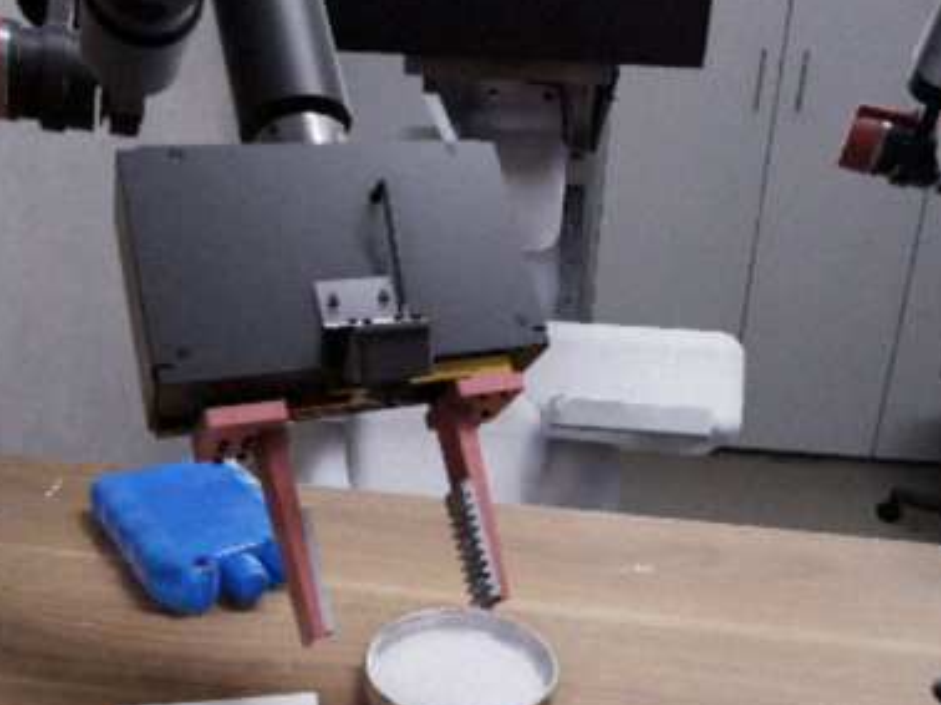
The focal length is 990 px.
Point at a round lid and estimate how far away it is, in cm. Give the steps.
Pixel: (411, 673)
Opposite edges: (365, 677), (557, 677)
Span in pixels = 557 - 365 = 192 px
True span ~ 8.7 cm
Depth = focal length * true span / span in pixels = 990 * 8.7 / 192 = 44.9 cm
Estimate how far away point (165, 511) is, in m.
0.544
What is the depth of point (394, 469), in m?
0.907
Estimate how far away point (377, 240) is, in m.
0.351
